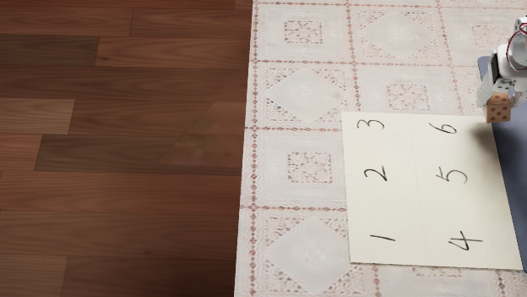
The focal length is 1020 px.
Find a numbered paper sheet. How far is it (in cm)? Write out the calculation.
Pixel: (426, 205)
Endpoints: (345, 187), (506, 193)
Size in pixels = √((506 − 345)² + (193 − 187)²) = 161 px
Real size ≈ 19.0 cm
Distance from the camera = focal length × real size / size in pixels = 1020 × 19.0 / 161 = 120.4 cm
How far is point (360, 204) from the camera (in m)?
1.194
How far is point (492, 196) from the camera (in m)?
1.203
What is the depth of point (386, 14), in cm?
148.6
